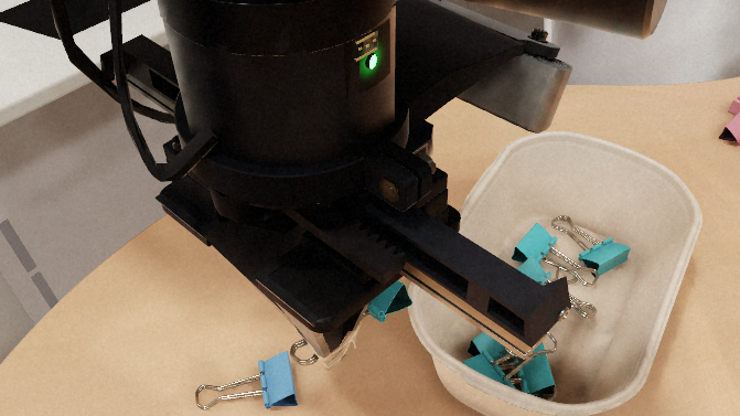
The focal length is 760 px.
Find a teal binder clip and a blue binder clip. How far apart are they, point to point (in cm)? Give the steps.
Teal binder clip: at (528, 380), depth ≈ 37.7 cm
Blue binder clip: at (280, 390), depth ≈ 36.8 cm
Gap in the image plane ≈ 12.1 cm
Depth gap = 37.7 - 36.8 = 0.9 cm
Total distance = sqrt(gap in the image plane^2 + depth gap^2) = sqrt(12.1^2 + 0.9^2) = 12.1 cm
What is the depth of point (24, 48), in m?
0.562
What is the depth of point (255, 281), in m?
0.250
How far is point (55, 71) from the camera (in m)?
0.548
